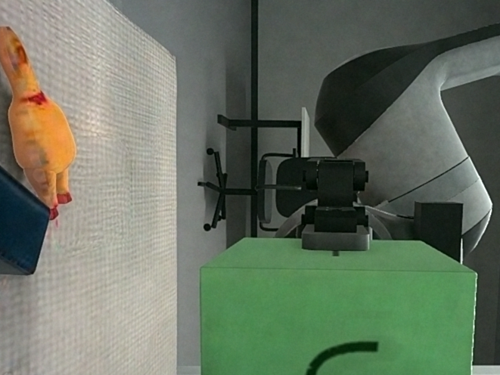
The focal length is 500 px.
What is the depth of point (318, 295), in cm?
12.4
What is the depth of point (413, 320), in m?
0.12
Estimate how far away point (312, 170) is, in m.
0.20
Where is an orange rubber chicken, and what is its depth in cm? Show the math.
Location: (41, 159)
Endpoints: (3, 25), (63, 204)
Span in pixels = √((63 - 3)² + (204 - 25)²) = 189 px
True span ≈ 15.1 cm
Distance from the camera = focal length · true span / span in pixels = 500 · 15.1 / 189 = 39.9 cm
